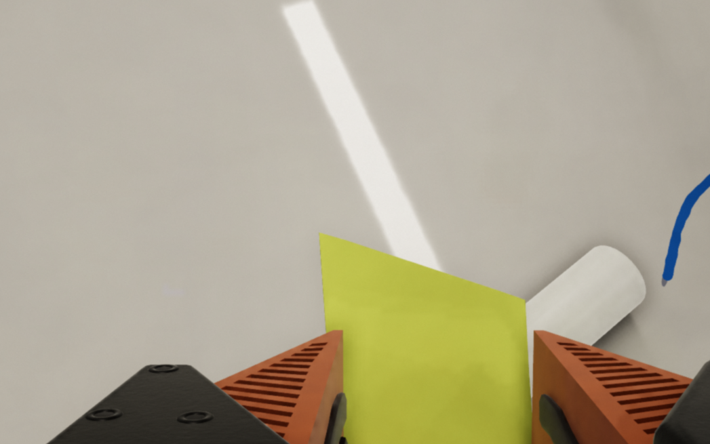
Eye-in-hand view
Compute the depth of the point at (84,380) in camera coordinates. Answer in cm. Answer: The camera is 22 cm from the point at (84,380).
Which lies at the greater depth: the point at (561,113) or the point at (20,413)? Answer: The point at (561,113), it's more distant.
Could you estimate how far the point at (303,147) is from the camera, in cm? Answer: 25 cm or so.
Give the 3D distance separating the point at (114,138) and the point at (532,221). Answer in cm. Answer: About 12 cm, straight-line.
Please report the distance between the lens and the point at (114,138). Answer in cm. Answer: Around 26 cm.
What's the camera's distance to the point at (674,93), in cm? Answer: Somewhere near 26 cm.
